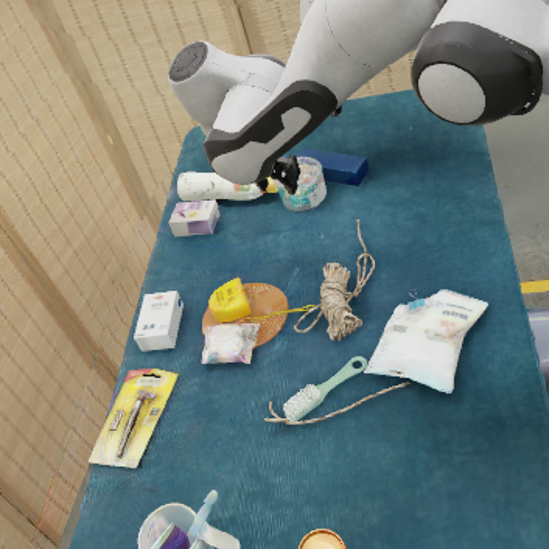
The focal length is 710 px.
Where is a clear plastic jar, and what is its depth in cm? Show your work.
Pixel: (307, 204)
Edges: (282, 202), (326, 189)
Size in pixels = √((326 − 282)² + (202 − 189)²) = 46 px
Actual size ≈ 9.3 cm
Distance from the camera = focal length × actual size ÷ size in pixels = 710 × 9.3 ÷ 46 = 143.5 cm
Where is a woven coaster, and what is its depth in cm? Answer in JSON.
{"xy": [265, 304], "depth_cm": 129.0}
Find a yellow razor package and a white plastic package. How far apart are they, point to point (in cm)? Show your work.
Yellow razor package: at (123, 444), depth ≈ 112.2 cm
White plastic package: at (402, 352), depth ≈ 110.3 cm
Offset in the image plane ≈ 46.1 cm
Depth offset = 112.2 − 110.3 = 1.9 cm
Straight-line distance = √(offset in the image plane² + depth offset²) = √(46.1² + 1.9²) = 46.1 cm
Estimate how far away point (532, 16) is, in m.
0.635
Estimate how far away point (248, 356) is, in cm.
120.1
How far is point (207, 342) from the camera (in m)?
1.239
